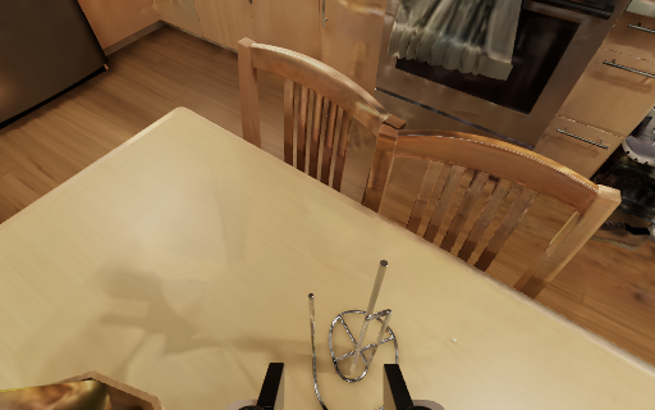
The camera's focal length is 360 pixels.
- Going 8 inches along the direction the fingers point: short of point (x=435, y=385) still?
- Yep
- Determine the lateral and vertical displacement of the end effector required to align it with point (x=435, y=385) in the tool frame. [inches]
- Adjust 5.8 inches right and 7.0 inches down.
- Should you shift left or right to be lined up with the paper towel holder at (x=384, y=323)?
- Right, I think.
- fingers to point (x=1, y=397) how far
[inches]
- I estimate 13.1 inches.
- State the distance between the gripper fingertips and point (x=430, y=378). [inches]
- 15.6 inches from the fingertips.
